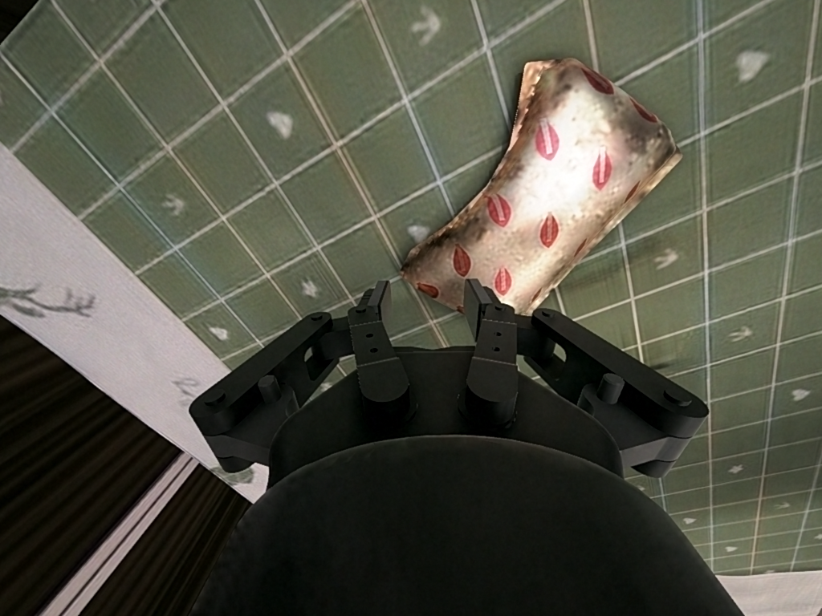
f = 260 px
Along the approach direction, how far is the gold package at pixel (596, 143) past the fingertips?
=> Roughly 0.023 m.
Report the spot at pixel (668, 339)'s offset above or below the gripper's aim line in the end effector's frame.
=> In the gripper's frame, the vertical correction needed to align with the spot at pixel (668, 339) is 0.058 m down.
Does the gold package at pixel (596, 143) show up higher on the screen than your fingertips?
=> Yes.
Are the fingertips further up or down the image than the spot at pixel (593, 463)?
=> The fingertips are further up in the image.
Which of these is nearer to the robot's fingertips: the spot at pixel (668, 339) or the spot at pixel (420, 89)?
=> The spot at pixel (420, 89).
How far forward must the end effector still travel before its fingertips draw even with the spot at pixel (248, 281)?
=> Looks like 0.051 m.
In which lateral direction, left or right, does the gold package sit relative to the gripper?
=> The answer is right.
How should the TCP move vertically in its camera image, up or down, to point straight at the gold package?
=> Direction: up.
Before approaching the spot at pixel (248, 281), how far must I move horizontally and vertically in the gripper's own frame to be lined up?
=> Go 0.145 m to the left and 0.011 m down.
